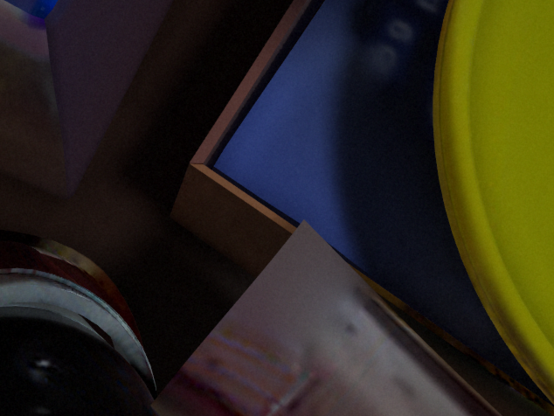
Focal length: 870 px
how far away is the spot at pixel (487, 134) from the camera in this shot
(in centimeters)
~19 cm
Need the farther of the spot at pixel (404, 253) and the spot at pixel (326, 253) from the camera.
the spot at pixel (404, 253)
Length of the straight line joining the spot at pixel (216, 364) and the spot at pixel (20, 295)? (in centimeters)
~5 cm
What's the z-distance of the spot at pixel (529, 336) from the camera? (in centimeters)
~17 cm
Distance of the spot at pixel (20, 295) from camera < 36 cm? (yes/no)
yes
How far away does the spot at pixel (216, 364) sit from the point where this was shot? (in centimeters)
~17 cm
